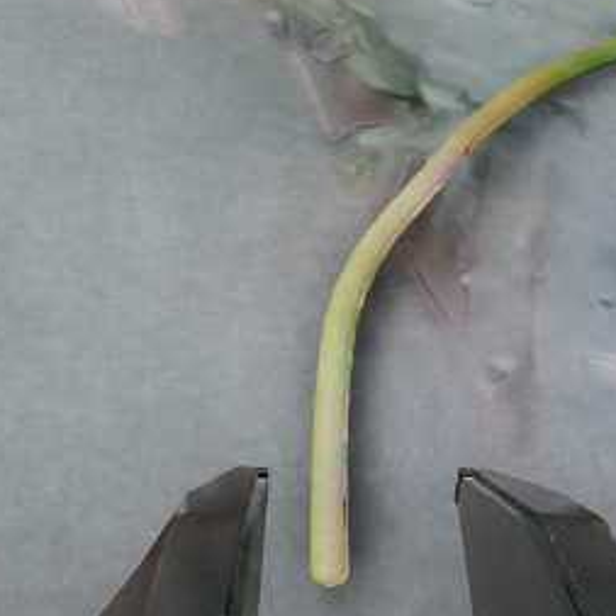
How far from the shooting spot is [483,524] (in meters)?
0.090

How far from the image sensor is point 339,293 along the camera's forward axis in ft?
0.534

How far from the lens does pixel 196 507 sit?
7.8cm

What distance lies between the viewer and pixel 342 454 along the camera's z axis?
144 millimetres

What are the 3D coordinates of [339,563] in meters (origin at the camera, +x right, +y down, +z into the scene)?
(0.006, 0.046, 0.131)

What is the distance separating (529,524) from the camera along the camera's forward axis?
76mm

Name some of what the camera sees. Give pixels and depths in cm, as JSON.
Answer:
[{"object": "yellow-green stem", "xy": [332, 342], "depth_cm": 15.7}]

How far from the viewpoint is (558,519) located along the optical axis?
74 mm

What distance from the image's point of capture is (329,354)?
0.510 ft

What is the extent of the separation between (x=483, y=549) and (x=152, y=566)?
0.040 m

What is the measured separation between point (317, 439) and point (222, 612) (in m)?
0.085

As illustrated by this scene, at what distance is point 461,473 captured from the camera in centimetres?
10.3

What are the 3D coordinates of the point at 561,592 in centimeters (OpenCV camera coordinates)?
(2.3, 2.6, 6.5)
